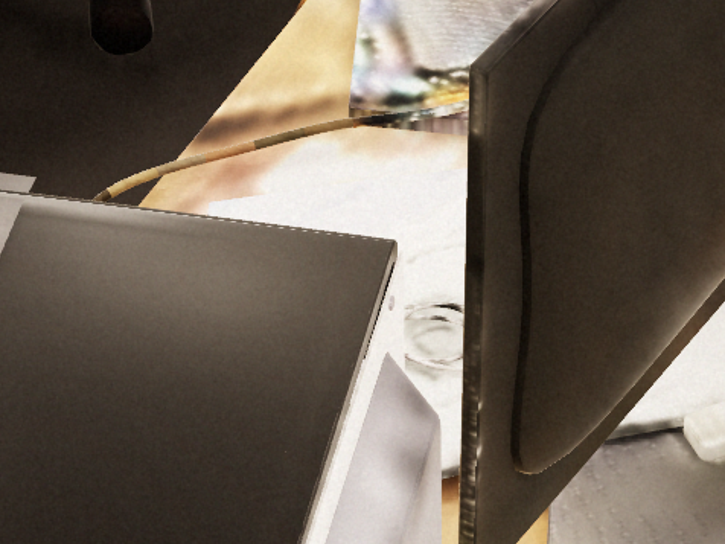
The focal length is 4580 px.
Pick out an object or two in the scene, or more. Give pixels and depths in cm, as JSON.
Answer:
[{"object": "monitor", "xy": [623, 70], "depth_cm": 246.4}]

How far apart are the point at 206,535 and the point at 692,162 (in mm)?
747

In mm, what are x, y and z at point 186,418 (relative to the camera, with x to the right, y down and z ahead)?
(-75, 63, 1957)

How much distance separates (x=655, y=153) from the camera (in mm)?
2534

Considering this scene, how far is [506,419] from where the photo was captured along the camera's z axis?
8.327ft

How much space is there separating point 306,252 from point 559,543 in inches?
31.03

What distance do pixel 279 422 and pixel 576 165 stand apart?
540 millimetres

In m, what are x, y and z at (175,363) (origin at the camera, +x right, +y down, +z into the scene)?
(-0.081, 0.040, 1.984)

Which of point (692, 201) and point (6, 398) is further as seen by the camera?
point (692, 201)

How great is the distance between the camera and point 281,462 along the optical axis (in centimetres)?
193.5

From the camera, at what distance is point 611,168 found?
8.179ft

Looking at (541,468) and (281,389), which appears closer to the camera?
(281,389)

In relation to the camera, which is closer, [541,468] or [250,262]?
[250,262]

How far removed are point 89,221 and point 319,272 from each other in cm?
11.0

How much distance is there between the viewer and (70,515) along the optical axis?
6.273 ft

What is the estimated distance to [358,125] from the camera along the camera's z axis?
3097 mm

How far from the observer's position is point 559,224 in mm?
2473

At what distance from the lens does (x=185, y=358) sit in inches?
78.20
